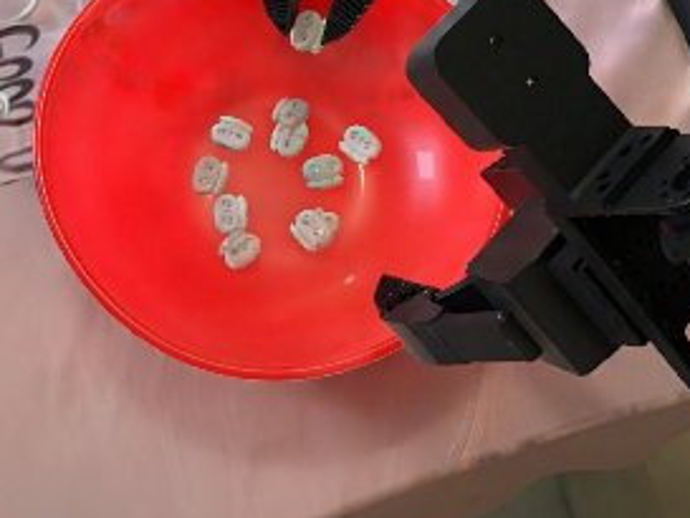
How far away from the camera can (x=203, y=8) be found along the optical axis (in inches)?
34.17

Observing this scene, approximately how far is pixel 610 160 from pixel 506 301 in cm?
8.6

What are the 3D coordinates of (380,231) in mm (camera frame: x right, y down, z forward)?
(20, -16, 861)

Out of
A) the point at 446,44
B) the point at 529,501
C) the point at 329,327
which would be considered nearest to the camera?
the point at 446,44

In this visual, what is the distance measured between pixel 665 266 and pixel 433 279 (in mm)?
259

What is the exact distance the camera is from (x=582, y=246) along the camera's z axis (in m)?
0.552

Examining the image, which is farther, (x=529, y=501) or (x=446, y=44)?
(x=529, y=501)

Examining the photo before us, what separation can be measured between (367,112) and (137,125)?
134 millimetres

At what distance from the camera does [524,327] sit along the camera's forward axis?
0.598 meters

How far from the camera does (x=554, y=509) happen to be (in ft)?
5.073

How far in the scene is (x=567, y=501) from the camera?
5.082 feet

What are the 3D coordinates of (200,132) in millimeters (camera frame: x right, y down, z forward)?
(-84, -74, 880)

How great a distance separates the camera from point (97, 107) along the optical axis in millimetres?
847

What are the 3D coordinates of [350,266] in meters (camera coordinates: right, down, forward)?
(0.003, 0.004, 0.855)

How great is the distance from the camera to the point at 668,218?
494mm

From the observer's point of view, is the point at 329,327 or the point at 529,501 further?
the point at 529,501

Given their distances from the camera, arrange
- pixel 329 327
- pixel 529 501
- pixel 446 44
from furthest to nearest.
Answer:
1. pixel 529 501
2. pixel 329 327
3. pixel 446 44

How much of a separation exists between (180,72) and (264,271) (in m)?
0.128

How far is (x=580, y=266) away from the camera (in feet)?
1.848

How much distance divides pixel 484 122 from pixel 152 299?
343 millimetres

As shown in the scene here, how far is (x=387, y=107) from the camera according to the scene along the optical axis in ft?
2.883

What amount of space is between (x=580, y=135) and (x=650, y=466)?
0.756m
